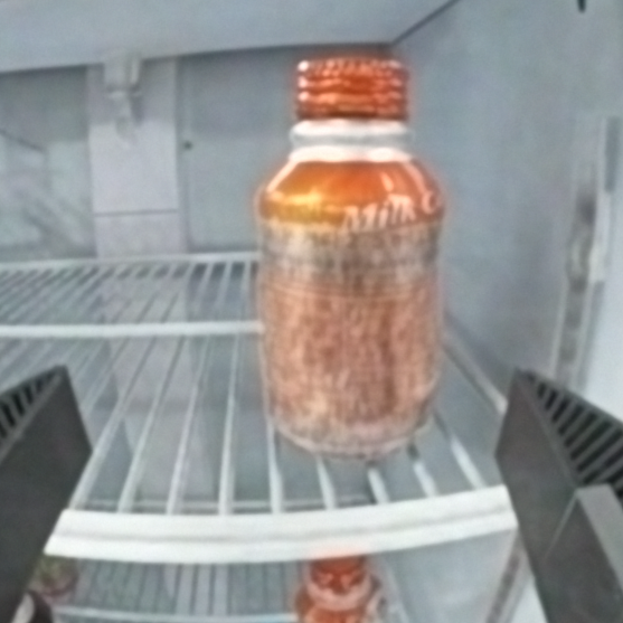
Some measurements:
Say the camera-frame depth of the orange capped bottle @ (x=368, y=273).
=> 13.7 cm.
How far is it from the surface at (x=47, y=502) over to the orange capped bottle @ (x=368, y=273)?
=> 10.0 cm.
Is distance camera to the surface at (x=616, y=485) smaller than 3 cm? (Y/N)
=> N.
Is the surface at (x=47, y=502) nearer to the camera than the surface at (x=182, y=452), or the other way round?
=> The surface at (x=47, y=502).
